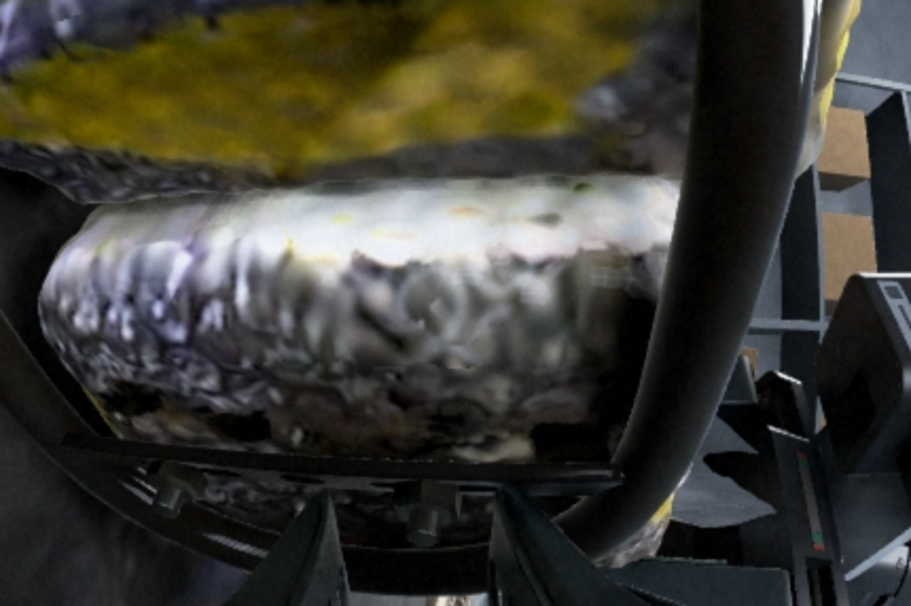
In the image seen by the wrist camera, must the arm shift upward or downward to aim at the point at (11, 100)? Answer in JSON.
Answer:
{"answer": "up"}
The point at (257, 492): still ahead of the fingertips after they advance 0.048 metres in the direction they face? Answer in JSON.
Answer:
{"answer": false}
Please state the horizontal and vertical adjustment that aligns the gripper's axis with the point at (289, 435). Give it in meters. Answer in JSON. Use signs: + is left and up.
Answer:
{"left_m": 0.022, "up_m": 0.007}
Would you say the point at (257, 492) is left or right of the gripper? Answer in JSON.
Answer:
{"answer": "left"}
Please estimate how far the point at (11, 100) lies ahead of the gripper tips along its pointing axis. Give it in meters. Answer in JSON.
Answer:
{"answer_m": 0.007}
